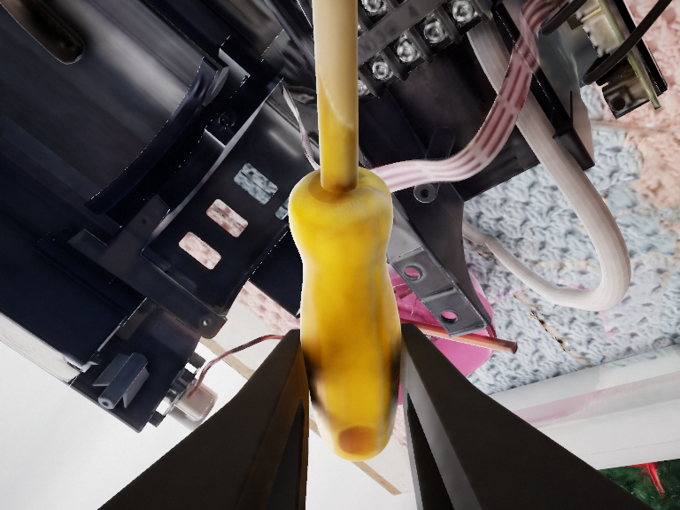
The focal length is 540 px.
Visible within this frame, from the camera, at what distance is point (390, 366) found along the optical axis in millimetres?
100

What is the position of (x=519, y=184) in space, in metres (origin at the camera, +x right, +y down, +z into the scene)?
(0.100, -0.039, 0.298)

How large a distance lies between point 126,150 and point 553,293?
270 millimetres

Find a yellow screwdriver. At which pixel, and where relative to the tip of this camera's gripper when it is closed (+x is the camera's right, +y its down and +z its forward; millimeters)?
(332, 335), offset (-4, -7, -26)

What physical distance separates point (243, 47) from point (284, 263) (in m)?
0.138

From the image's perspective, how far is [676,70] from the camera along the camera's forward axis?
0.796 feet

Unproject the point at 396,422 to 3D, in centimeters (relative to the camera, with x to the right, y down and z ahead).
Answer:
(4.8, 14.5, 46.2)

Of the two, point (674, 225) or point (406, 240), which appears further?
point (674, 225)

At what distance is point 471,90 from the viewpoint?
16.2 cm

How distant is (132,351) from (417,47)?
22.9cm

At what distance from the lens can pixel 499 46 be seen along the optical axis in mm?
137

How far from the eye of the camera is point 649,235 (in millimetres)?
289

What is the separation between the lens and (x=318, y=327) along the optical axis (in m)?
0.093

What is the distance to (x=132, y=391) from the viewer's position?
273 mm

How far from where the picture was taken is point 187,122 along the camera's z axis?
30.4cm

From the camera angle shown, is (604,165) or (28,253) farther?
(604,165)

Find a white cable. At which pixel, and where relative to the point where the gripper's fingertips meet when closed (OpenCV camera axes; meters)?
(604, 232), offset (0.067, -0.027, 0.024)

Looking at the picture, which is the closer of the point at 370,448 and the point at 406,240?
the point at 370,448

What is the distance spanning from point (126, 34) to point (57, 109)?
8.5cm
